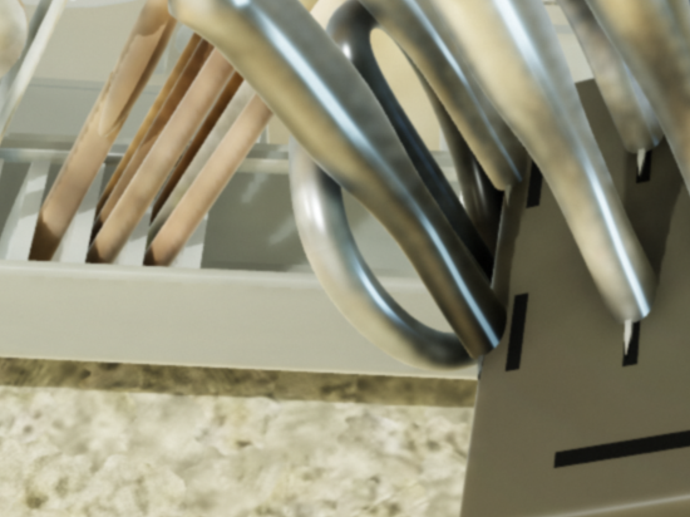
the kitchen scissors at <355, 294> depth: 40.2cm.
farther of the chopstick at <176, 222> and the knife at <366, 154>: The chopstick.
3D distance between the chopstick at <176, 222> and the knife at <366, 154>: 16.2cm.
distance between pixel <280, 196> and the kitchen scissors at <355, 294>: 18.5cm.
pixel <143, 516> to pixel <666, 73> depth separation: 21.6cm.
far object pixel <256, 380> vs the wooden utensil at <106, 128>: Pixel <256, 380>.
